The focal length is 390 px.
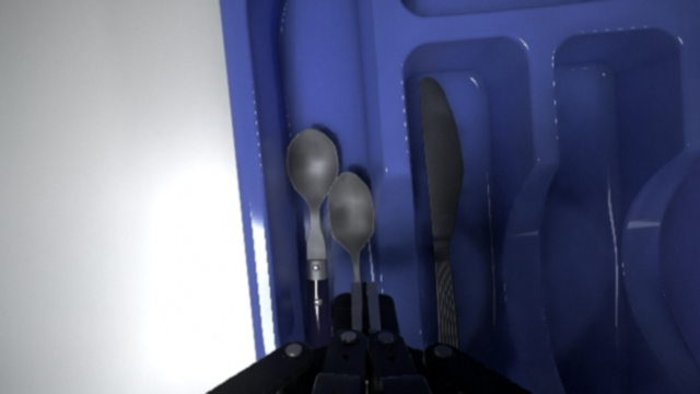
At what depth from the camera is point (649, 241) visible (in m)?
0.219

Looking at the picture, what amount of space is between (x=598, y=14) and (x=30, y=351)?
0.345 meters

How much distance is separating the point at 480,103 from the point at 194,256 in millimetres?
183

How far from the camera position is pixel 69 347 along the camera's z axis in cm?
22.9

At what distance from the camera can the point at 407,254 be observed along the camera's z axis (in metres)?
0.218

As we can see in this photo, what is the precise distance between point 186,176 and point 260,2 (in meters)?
0.101

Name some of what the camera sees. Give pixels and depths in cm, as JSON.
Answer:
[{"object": "teaspoon", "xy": [303, 153], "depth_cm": 21.5}, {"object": "silver spoon", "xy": [342, 216], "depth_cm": 21.9}, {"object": "knife", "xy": [451, 169], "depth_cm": 21.7}]

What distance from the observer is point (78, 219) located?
0.736 feet

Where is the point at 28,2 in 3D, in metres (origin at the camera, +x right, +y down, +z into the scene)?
(-0.177, -0.107, 0.217)

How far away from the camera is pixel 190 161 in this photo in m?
0.222

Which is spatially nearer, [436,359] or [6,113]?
[436,359]

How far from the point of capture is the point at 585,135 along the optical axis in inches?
8.65

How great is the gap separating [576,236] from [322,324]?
15.1cm

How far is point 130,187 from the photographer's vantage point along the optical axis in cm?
22.3

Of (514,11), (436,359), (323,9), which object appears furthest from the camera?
(323,9)

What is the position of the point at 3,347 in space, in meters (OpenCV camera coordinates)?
(-0.201, 0.087, 0.229)

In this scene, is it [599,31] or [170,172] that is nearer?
[599,31]

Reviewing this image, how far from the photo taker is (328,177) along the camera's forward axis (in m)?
0.217
